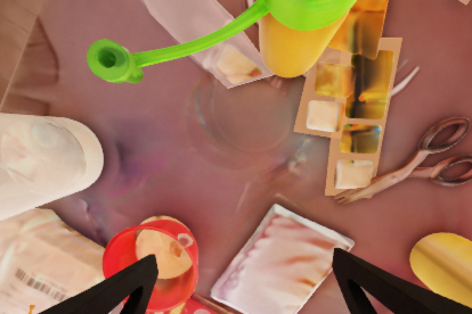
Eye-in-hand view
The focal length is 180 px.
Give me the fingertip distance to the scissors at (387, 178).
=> 7in
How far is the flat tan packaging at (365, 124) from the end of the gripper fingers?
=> 7in
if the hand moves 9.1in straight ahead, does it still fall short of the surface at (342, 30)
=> no
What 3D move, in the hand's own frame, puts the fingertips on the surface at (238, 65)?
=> left 0in, up 5in, forward 5in
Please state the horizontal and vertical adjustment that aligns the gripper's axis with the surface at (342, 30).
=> right 4in, up 6in
